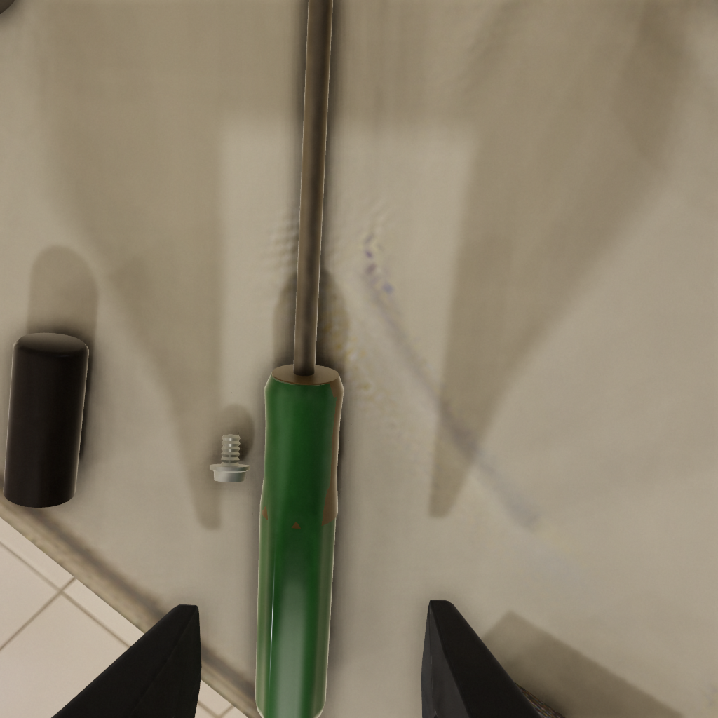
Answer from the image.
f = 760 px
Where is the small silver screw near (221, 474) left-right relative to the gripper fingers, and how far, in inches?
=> 0.5 in left
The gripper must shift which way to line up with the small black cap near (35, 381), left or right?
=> Left
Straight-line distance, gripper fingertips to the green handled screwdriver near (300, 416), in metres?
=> 0.033 m
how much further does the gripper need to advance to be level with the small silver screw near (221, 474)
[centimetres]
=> 1.1 cm
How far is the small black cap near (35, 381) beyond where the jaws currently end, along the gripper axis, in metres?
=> 0.008 m
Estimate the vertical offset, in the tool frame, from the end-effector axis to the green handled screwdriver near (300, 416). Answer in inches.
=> 1.3 in up
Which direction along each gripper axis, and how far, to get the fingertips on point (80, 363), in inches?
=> 1.3 in left, 1.5 in up and 0.5 in forward
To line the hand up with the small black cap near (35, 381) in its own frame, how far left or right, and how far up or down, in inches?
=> 1.5 in left and 1.4 in up
